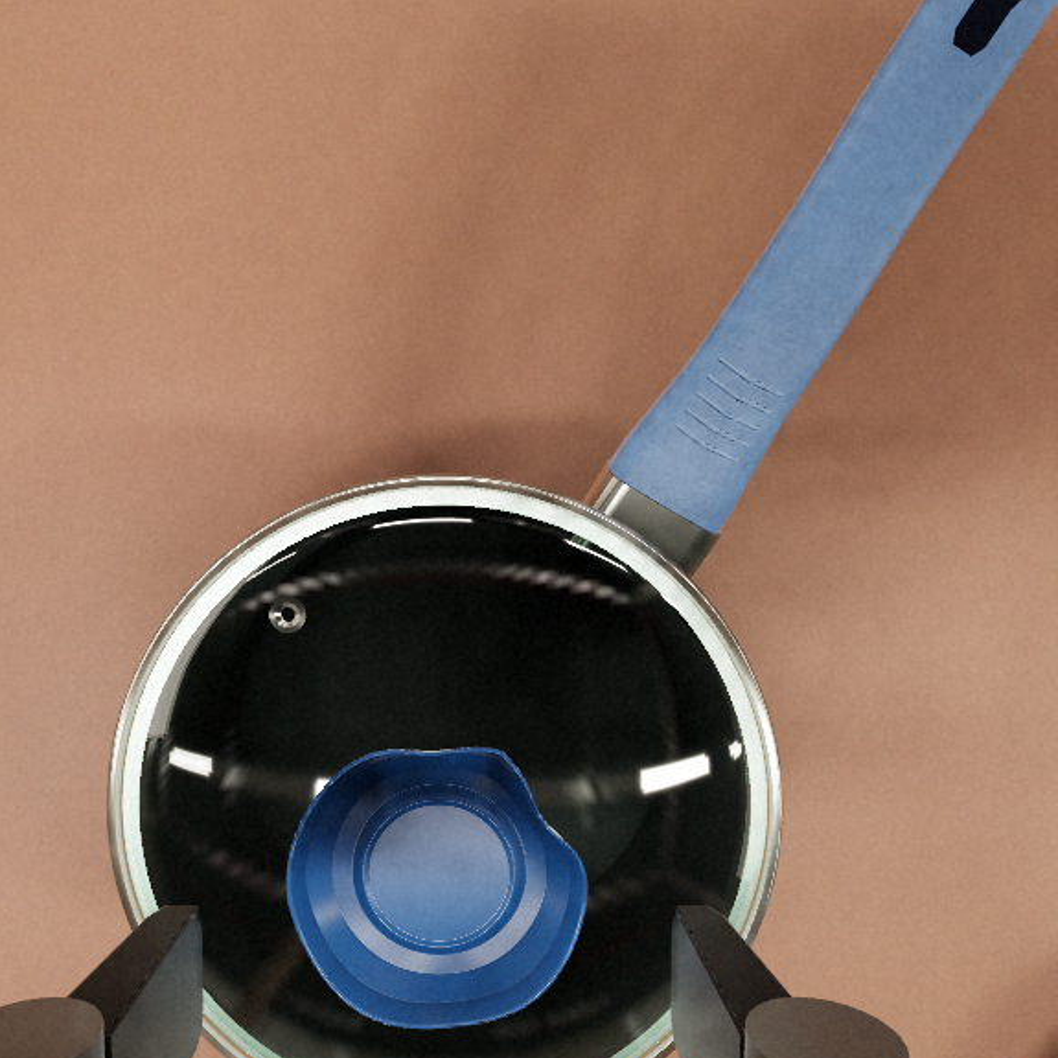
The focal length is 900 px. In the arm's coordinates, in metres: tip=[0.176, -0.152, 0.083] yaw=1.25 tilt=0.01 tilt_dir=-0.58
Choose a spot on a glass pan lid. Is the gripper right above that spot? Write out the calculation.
Glass pan lid: pixel (466, 689)
Where the gripper would land: (444, 868)
Gap right in the image ≈ 0.004 m
Gap up in the image ≈ 0.034 m
Image right, in the arm's axes = (cos(yaw), sin(yaw)) = (cos(1.25), sin(1.25)) = (0.315, 0.949)
Image up, in the arm's axes = (-sin(yaw), cos(yaw)) = (-0.949, 0.315)
Move = gap right * image right + gap up * image up = 0.004 * (0.315, 0.949) + 0.034 * (-0.949, 0.315) = (-0.031, 0.015) m
Goal = tip + move = (0.176, -0.152) + (-0.031, 0.015) = (0.145, -0.137) m
Length of the move = sqrt((-0.031)^2 + 0.015^2) = 0.034 m
Lined up (within 0.02 m)? 0.034 >= 0.02, so no
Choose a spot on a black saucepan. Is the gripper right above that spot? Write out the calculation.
Black saucepan: pixel (812, 273)
Where the gripper would land: (444, 868)
Gap right in the image ≈ 0.086 m
Gap up in the image ≈ 0.133 m
Image right, in the arm's axes = (cos(yaw), sin(yaw)) = (cos(1.25), sin(1.25)) = (0.315, 0.949)
Image up, in the arm's axes = (-sin(yaw), cos(yaw)) = (-0.949, 0.315)
Move = gap right * image right + gap up * image up = 0.086 * (0.315, 0.949) + 0.133 * (-0.949, 0.315) = (-0.099, 0.124) m
Goal = tip + move = (0.176, -0.152) + (-0.099, 0.124) = (0.077, -0.028) m
Length of the move = sqrt((-0.099)^2 + 0.124^2) = 0.159 m
Lined up (within 0.02 m)? 0.159 >= 0.02, so no
